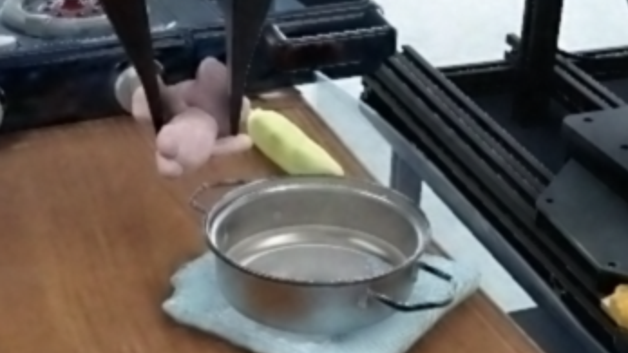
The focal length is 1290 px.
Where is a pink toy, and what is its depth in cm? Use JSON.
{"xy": [190, 113], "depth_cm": 57.5}
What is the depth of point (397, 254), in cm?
59.9
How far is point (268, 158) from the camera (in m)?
0.713
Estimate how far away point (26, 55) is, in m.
0.720
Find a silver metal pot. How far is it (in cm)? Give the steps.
Location: (277, 259)
Edges: (215, 262), (428, 244)
Size in pixels = sqrt((428 - 215)^2 + (262 - 244)^2) = 214 px
Physical size ≈ 9.2 cm
Depth = focal length * physical size / size in pixels = 1290 * 9.2 / 214 = 55.5 cm
